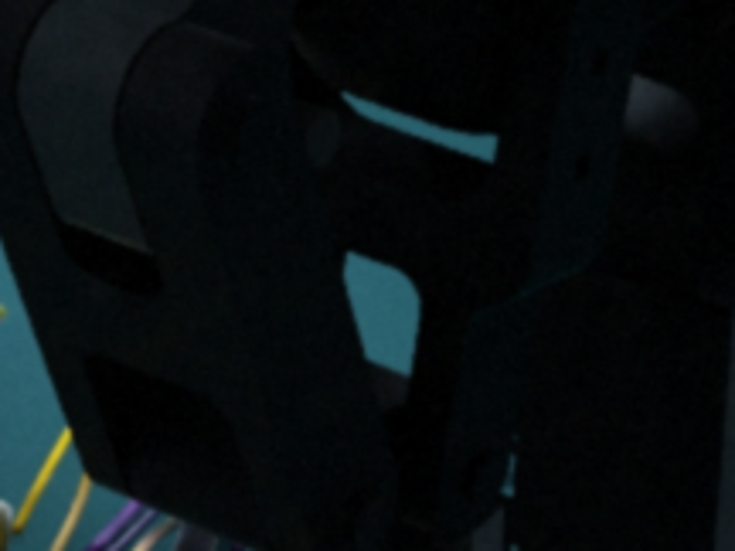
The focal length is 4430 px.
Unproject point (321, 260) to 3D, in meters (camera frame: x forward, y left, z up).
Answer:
(0.345, 0.004, 0.001)

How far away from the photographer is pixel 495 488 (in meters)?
0.380

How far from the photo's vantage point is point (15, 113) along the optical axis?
0.334 metres

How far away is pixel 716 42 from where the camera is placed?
0.397 metres

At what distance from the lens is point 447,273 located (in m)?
0.369

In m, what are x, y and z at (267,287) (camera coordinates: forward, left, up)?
(0.340, 0.008, -0.001)

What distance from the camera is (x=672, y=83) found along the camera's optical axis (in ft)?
1.326

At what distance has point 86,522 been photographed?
23.94 inches

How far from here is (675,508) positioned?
0.429 metres

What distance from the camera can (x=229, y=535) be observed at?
36.6 cm

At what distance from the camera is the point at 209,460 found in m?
0.365
